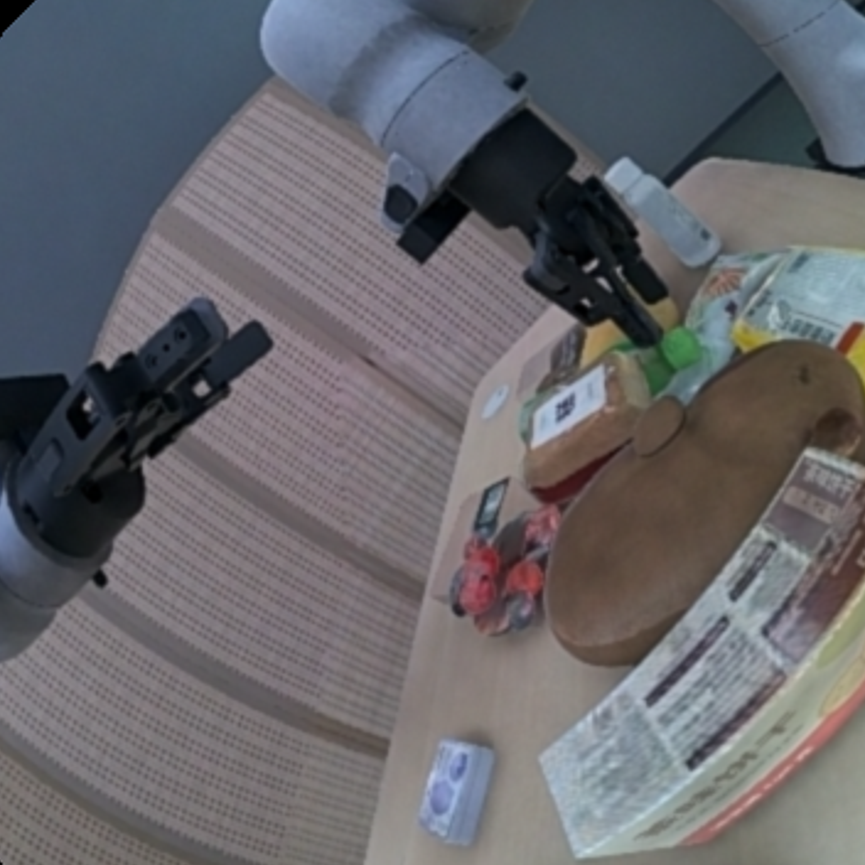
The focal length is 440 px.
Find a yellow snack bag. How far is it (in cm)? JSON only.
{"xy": [851, 305], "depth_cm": 18.0}
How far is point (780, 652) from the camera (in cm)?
9.2
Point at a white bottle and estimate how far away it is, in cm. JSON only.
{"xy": [701, 242], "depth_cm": 40.8}
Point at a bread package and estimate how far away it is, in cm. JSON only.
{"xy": [605, 387], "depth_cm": 28.7}
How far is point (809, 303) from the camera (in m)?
0.211
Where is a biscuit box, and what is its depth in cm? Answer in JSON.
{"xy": [799, 657], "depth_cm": 8.6}
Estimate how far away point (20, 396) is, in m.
0.145
